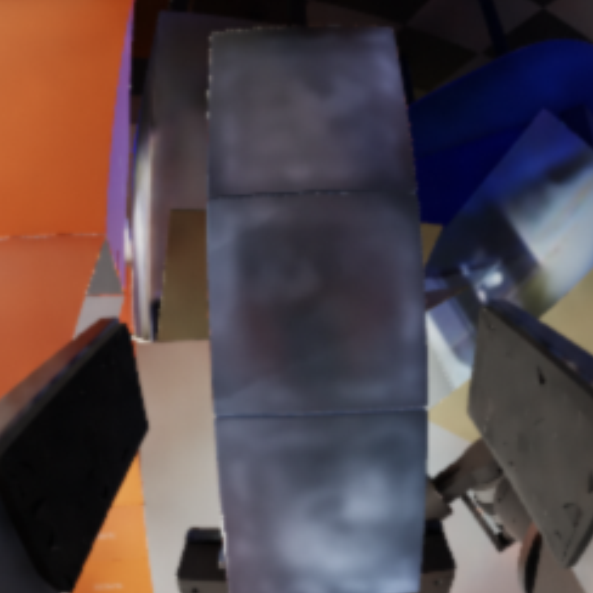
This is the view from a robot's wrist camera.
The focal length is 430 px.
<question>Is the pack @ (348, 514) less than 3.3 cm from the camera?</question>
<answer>no</answer>
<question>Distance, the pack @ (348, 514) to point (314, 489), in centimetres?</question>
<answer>about 0.9 cm</answer>
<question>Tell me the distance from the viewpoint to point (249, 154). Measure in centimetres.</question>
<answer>about 8.6 cm</answer>
